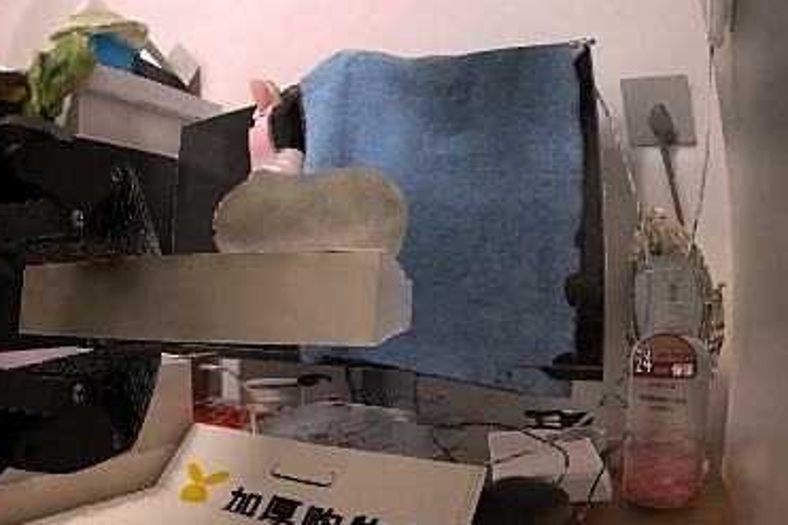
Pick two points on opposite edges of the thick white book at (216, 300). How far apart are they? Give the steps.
Actual span ≈ 2.5 cm
Edge pixels: (216, 252), (216, 341)
Span in pixels = 341 − 252 = 89 px
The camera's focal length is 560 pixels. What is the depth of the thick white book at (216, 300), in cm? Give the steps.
Depth = focal length × actual span / span in pixels = 560 × 2.5 / 89 = 15.7 cm
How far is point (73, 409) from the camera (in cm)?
12.4
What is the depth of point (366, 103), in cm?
59.5
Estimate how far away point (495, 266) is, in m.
0.54
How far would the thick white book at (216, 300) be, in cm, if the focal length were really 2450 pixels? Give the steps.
Depth = focal length × actual span / span in pixels = 2450 × 2.5 / 89 = 68.8 cm
